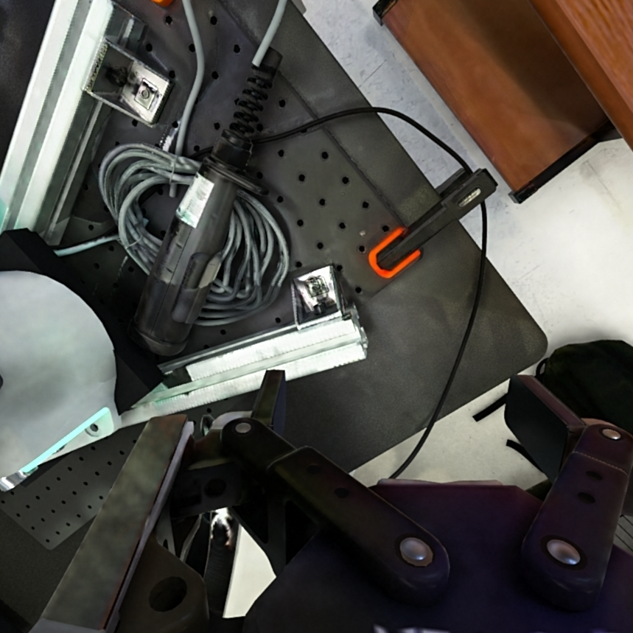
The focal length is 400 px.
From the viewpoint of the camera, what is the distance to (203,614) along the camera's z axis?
6.4 centimetres

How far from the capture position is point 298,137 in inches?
12.51

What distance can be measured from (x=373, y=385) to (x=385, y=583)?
0.326 m

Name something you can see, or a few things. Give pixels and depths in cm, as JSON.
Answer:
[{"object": "black cylinder", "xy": [183, 278], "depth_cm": 32.8}, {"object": "grey cable", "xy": [138, 250], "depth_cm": 34.3}]

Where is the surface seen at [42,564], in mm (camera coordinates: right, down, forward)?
(-384, 348, 560)

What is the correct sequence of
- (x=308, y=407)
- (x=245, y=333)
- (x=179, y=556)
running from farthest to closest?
(x=308, y=407) > (x=245, y=333) > (x=179, y=556)

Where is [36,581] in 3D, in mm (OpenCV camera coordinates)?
(-403, 381, 575)

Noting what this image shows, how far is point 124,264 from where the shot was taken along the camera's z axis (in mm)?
379

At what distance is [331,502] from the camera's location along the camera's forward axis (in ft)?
0.254

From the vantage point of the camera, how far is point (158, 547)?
0.237 ft

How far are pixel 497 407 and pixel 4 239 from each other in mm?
1124

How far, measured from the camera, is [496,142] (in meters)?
0.869

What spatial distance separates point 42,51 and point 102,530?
0.355 meters

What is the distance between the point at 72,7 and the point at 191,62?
3.17 inches

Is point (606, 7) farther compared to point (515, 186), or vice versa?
point (515, 186)

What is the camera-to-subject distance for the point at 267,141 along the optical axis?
1.044 feet

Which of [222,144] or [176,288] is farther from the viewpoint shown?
[176,288]

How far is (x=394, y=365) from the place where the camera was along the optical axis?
37.7 cm
